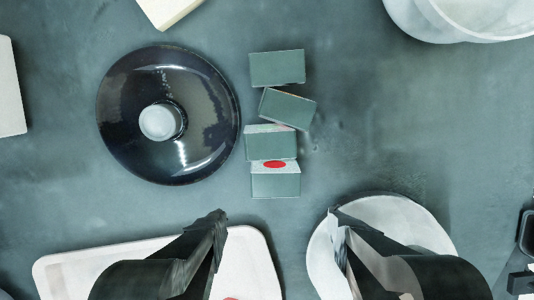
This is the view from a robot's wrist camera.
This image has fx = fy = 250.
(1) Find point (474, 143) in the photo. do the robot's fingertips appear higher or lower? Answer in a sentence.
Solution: In the photo, the robot's fingertips appear lower than point (474, 143).
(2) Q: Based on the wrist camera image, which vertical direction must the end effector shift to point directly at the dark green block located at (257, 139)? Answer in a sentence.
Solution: In this camera frame, the fingers aim at the dark green block located at (257, 139) once they move up.
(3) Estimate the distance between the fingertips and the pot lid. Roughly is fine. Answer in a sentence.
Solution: Right now, the pot lid is 4 inches from the gripper tips.
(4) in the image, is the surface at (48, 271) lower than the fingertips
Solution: Yes.
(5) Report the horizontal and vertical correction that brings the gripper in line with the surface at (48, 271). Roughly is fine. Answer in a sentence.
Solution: Relative to where the gripper currently aims, the surface at (48, 271) lies 8 inches to the left and 4 inches down.
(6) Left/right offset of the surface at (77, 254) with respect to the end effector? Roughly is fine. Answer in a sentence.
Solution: The lateral offset of the surface at (77, 254) from the gripper fingertips is 7 inches to the left.
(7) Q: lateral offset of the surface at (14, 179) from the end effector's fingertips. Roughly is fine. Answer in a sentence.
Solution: To line the gripper up with the surface at (14, 179), it needs to move 9 inches to the left.
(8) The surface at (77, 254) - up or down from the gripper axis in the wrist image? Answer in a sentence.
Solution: For pointing at the surface at (77, 254), the required shift in the wrist image is down.
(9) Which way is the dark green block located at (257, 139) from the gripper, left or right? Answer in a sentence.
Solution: The dark green block located at (257, 139) lies to the gripper's left.
